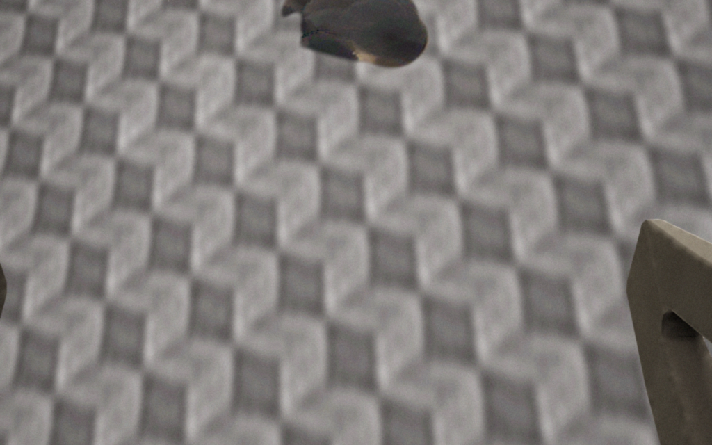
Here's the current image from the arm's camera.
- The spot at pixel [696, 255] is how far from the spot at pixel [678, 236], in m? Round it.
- 0.01 m
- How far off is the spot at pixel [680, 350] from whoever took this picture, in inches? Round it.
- 4 in
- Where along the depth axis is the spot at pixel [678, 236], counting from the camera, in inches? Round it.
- 4 in
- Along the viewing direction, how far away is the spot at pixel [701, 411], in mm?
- 109 mm
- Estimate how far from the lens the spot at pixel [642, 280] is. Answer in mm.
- 123 mm
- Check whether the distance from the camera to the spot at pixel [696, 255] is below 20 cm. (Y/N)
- Y
